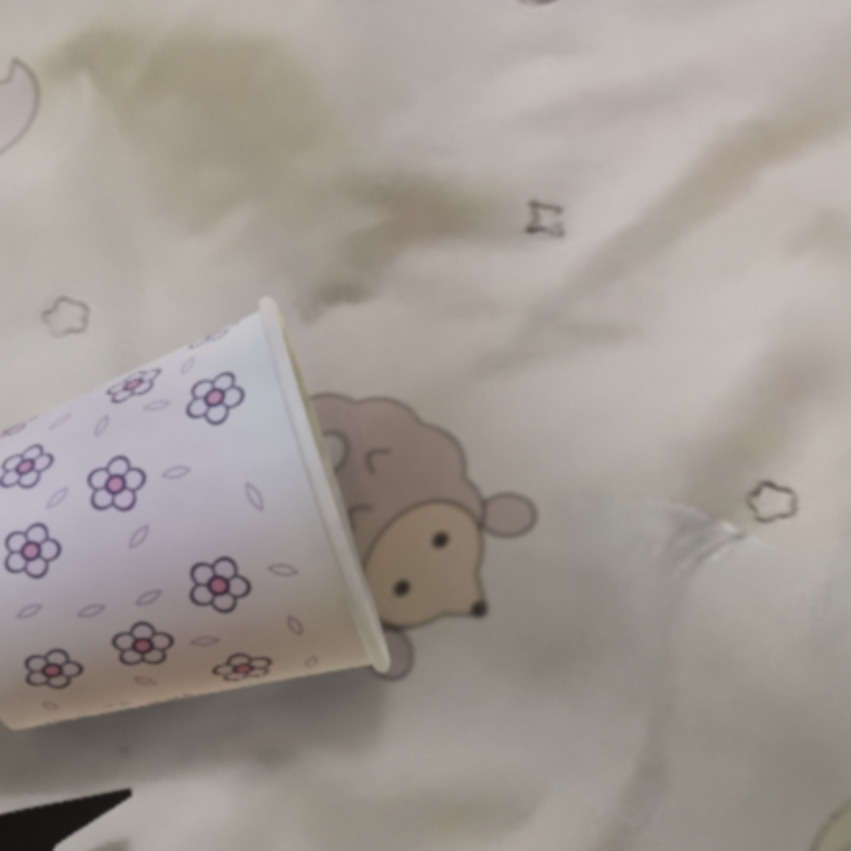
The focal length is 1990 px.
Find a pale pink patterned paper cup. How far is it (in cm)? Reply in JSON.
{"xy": [80, 540], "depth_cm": 35.1}
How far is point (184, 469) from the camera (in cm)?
34.7
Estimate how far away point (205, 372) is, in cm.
35.4
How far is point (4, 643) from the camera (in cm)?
35.8
